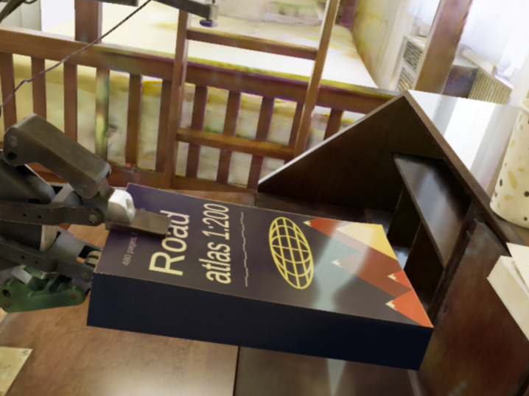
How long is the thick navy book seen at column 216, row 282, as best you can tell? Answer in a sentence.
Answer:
The actual length of the thick navy book seen at column 216, row 282 is close to 190 mm.
